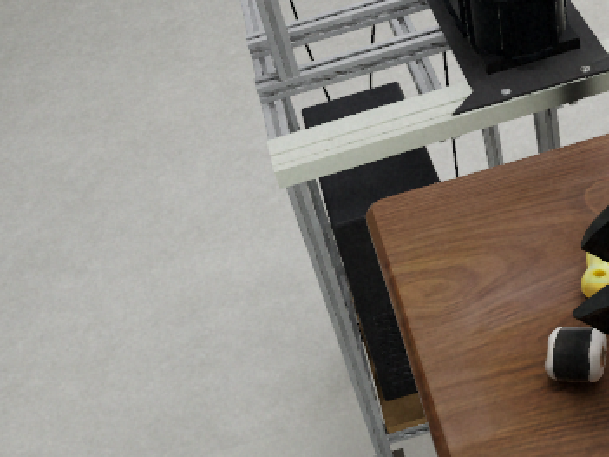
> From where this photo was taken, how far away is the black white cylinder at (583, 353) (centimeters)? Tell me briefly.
About 64.2 centimetres from the camera.
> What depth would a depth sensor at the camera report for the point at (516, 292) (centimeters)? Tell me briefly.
73.8 centimetres.
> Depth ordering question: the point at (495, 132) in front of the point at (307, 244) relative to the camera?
No.
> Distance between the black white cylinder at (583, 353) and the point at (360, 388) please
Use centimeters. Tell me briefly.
Roughly 59.6 centimetres.
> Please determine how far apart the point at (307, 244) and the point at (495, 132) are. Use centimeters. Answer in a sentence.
It comes to 44.0 centimetres.
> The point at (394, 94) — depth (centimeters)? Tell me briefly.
126.5 centimetres.
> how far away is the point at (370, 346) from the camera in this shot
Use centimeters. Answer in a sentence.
The point at (370, 346) sits about 122.1 centimetres away.
